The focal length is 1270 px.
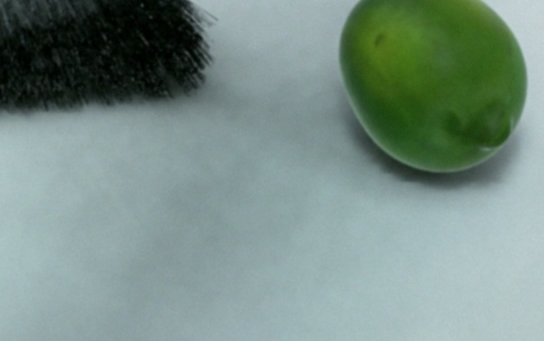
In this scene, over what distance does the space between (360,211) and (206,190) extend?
58 mm

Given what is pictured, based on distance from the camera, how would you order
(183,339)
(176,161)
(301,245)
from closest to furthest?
1. (183,339)
2. (301,245)
3. (176,161)

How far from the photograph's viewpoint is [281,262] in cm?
44.4

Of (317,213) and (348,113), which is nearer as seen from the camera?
(317,213)

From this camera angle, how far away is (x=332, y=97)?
20.16 inches

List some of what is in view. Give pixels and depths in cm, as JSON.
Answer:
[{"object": "green lime", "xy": [465, 96], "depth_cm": 43.2}]

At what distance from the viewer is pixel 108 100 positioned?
51.9 centimetres

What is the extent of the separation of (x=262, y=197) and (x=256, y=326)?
0.063 m

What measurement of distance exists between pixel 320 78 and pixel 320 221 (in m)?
0.085

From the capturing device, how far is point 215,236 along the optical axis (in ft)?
1.493

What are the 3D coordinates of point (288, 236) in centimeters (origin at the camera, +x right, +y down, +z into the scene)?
(0.6, 2.3, 45.3)

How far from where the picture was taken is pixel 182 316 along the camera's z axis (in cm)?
42.7

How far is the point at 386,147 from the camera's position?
46.0cm

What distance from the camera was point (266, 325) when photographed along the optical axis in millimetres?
422

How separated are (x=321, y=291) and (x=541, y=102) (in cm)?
13.3

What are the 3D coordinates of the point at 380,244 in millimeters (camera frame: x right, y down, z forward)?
(38, 26, 448)

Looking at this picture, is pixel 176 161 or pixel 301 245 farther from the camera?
pixel 176 161

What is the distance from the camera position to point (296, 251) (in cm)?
44.7
